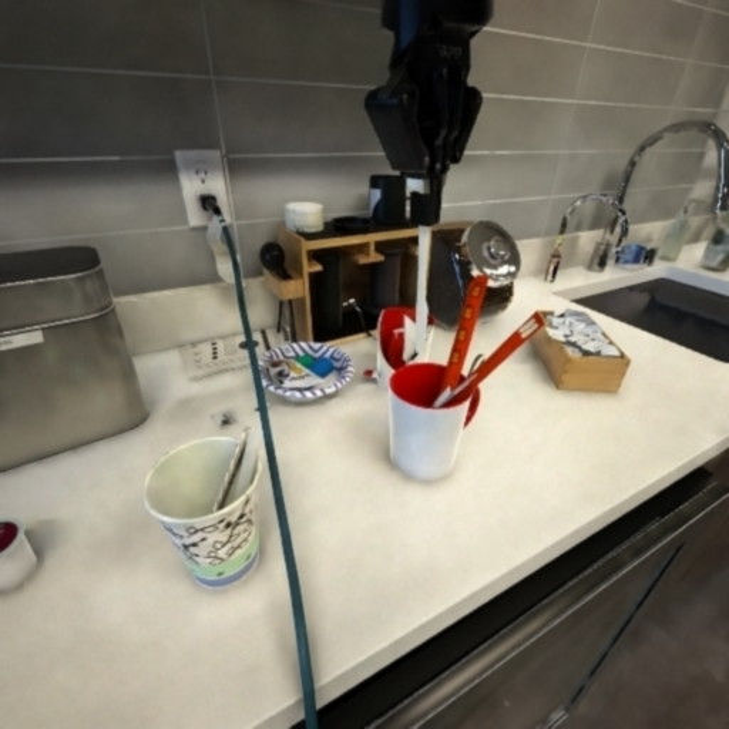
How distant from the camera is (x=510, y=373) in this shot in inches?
26.18

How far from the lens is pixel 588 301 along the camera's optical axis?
110.0 centimetres

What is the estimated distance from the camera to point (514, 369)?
0.677 meters

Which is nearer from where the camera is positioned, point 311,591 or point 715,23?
point 311,591

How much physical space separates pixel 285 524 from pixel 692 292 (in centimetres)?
137.4

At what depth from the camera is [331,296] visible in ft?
2.360

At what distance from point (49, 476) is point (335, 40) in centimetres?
74.6

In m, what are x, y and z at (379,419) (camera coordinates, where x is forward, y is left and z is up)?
(0.557, -0.021, -0.077)

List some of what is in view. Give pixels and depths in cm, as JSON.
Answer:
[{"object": "patterned paper coffee cup", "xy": [165, 487], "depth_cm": 33.4}, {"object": "black container", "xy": [395, 194], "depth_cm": 69.5}, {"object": "blue cable", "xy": [219, 249], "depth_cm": 63.6}, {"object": "off-white utensil", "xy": [422, 278], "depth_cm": 36.4}, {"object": "paper card", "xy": [222, 352], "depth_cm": 70.6}]

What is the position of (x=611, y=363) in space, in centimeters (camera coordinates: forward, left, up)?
(59.3, -36.9, 0.1)

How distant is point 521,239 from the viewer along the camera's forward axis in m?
1.050

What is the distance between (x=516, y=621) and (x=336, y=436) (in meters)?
0.277

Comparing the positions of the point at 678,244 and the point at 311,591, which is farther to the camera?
the point at 678,244

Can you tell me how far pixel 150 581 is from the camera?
1.170 ft

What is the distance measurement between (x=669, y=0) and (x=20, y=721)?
157.4cm

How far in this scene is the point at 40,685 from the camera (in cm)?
29.0

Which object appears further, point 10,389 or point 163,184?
point 163,184

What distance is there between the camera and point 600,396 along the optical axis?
0.613 meters
